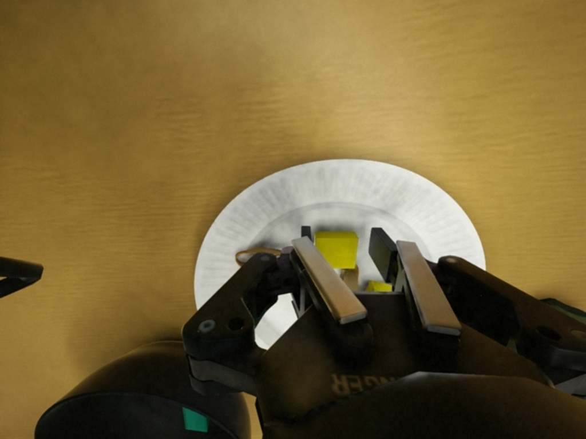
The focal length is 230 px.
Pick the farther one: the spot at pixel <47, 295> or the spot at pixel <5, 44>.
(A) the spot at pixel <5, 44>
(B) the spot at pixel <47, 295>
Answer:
B
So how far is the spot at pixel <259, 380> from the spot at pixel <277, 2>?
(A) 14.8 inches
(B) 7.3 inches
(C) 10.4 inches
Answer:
B
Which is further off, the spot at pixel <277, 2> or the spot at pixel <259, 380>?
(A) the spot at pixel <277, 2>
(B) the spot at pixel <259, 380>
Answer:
A
